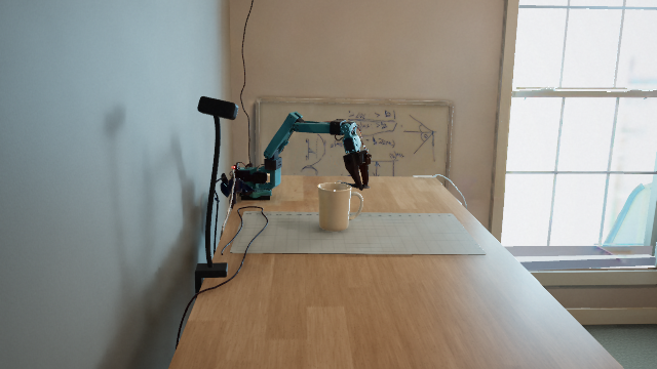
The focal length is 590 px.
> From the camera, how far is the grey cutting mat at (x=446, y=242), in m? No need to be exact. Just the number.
1.3
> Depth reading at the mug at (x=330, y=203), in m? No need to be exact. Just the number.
1.3
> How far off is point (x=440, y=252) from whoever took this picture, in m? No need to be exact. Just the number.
1.2
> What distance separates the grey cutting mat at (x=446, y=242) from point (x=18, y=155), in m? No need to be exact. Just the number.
0.9
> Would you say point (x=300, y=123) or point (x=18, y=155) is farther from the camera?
point (x=300, y=123)
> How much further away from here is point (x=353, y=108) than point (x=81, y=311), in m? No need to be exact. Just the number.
1.8
